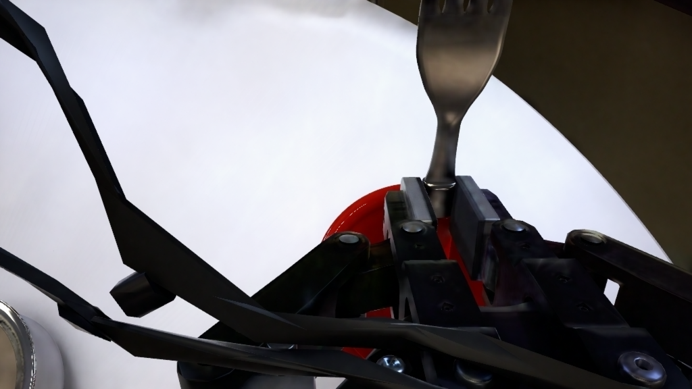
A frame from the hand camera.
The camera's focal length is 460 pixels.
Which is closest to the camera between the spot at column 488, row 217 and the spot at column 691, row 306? spot at column 691, row 306
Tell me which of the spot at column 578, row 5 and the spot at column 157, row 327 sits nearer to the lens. spot at column 157, row 327
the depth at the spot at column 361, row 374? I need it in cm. 6.7
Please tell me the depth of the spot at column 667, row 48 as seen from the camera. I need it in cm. 131.3
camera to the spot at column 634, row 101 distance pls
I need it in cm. 123.3
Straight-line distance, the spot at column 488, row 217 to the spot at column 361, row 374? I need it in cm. 7.9
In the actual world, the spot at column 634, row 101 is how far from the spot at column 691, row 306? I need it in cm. 136.6
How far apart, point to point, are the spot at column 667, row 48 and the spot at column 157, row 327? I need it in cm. 155.6
